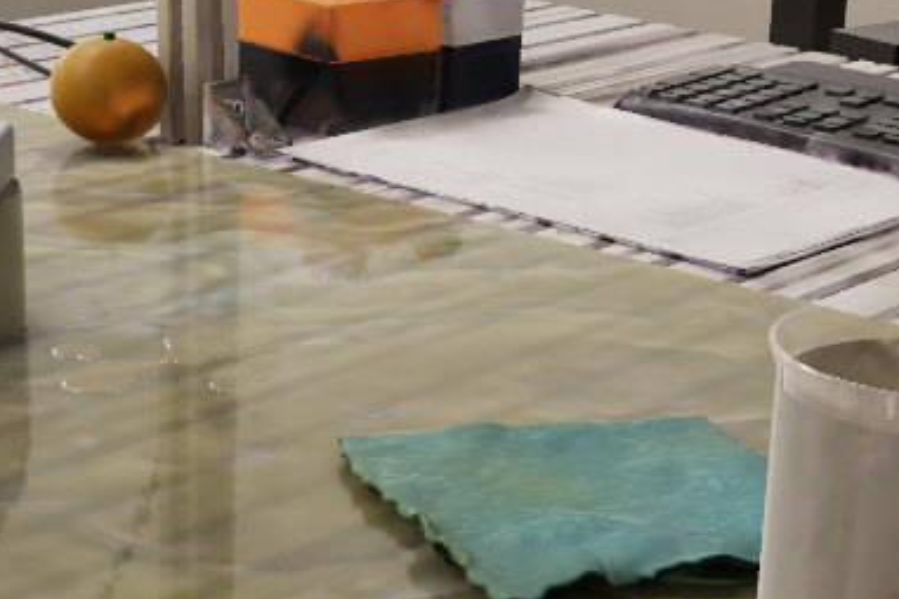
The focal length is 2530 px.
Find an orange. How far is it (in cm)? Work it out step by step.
Pixel: (97, 93)
Opposite edges: (68, 49), (150, 131)
Size in the image = √((150 - 68)² + (131 - 49)²) = 116 px
Actual size ≈ 5.8 cm
Depth = focal length · actual size / size in the image = 2530 · 5.8 / 116 = 126.5 cm
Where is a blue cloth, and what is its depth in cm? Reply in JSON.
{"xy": [647, 477], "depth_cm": 89.4}
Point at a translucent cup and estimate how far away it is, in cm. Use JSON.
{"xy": [897, 574], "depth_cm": 65.3}
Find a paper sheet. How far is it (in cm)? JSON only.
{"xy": [654, 166], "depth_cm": 134.9}
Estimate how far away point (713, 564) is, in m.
0.829
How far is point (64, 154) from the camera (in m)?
1.314
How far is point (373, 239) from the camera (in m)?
1.196
